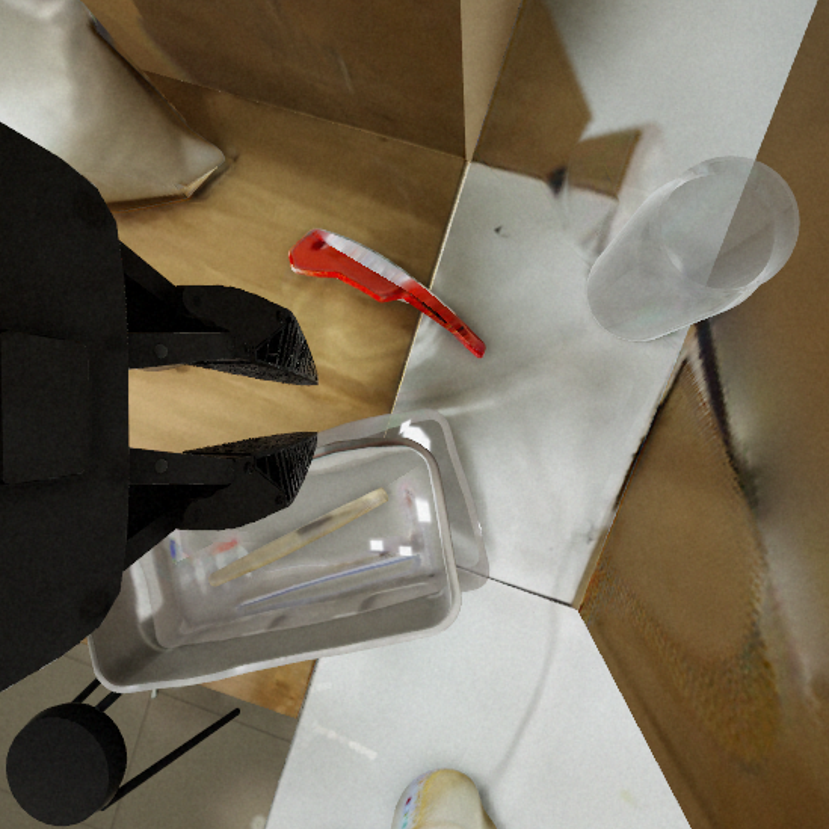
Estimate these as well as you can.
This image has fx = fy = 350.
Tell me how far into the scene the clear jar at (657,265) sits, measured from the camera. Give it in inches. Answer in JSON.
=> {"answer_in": 7}
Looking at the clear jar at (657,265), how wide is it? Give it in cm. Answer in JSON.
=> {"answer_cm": 7}
